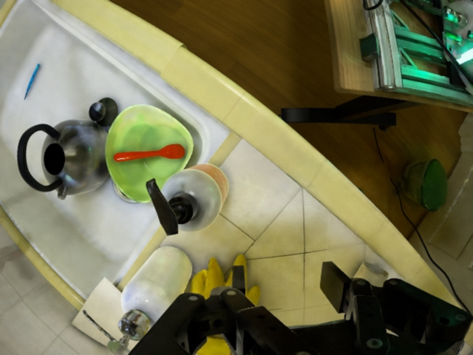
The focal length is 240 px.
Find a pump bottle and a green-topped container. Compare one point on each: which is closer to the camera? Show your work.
Pump bottle: at (213, 188), depth ≈ 23.7 cm
Green-topped container: at (431, 179), depth ≈ 100.3 cm
Compare the depths: 23.7 < 100.3
Answer: pump bottle
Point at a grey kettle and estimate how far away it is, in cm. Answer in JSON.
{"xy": [68, 168], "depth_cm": 42.5}
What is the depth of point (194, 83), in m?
0.332
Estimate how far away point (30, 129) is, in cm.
33.6
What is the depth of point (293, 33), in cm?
115.9
